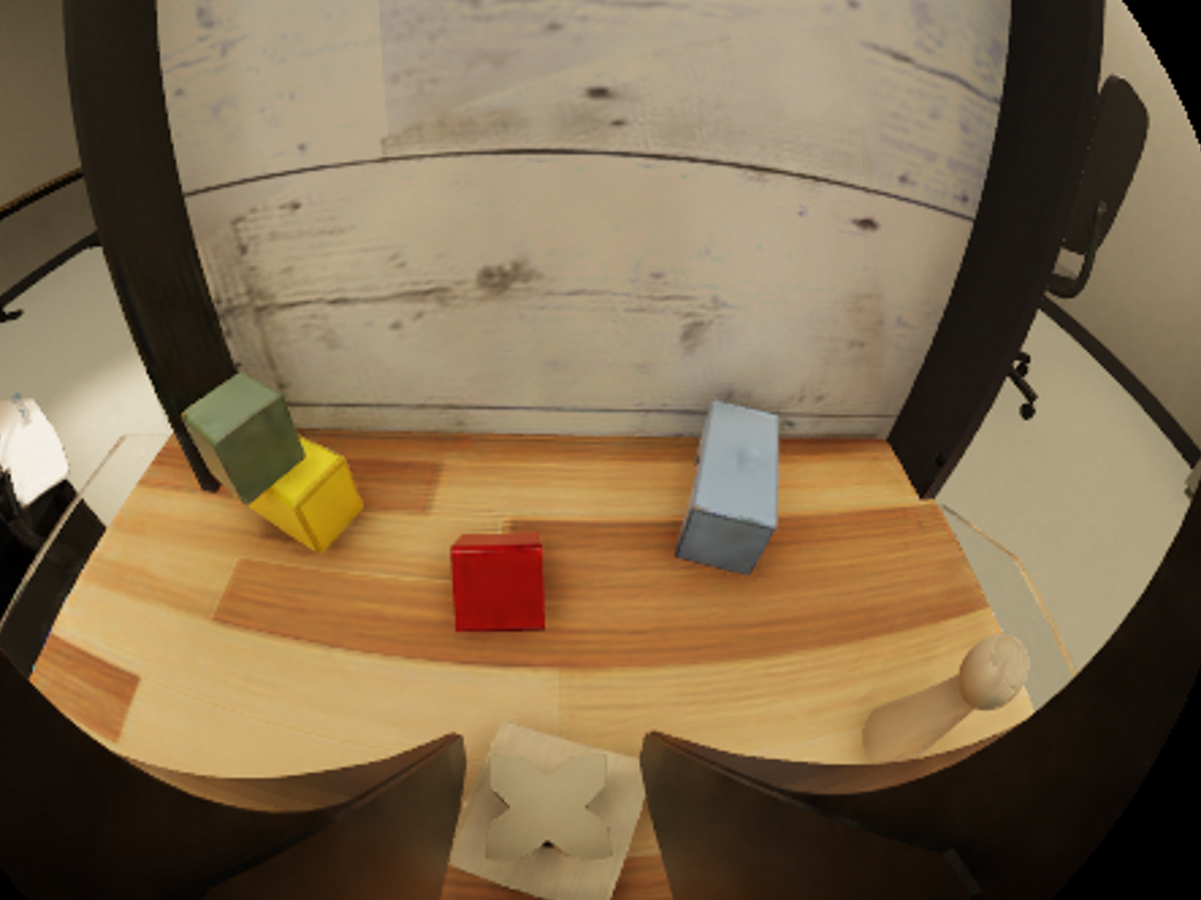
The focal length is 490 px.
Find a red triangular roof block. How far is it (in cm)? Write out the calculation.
Location: (516, 603)
Edge pixels: (452, 585), (542, 581)
Apparent span = sqrt((542 - 452)^2 + (585 - 581)^2) = 90 px
Real span ≈ 2.8 cm
Depth = focal length * real span / apparent span = 490 * 2.8 / 90 = 15.2 cm
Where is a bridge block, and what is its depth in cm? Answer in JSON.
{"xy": [719, 513], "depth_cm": 14.6}
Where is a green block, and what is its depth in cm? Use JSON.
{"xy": [250, 418], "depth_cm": 13.6}
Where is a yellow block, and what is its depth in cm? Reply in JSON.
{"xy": [323, 483], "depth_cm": 15.7}
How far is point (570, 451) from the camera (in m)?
0.211
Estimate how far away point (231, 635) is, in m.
0.135
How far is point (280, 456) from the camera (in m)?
0.152
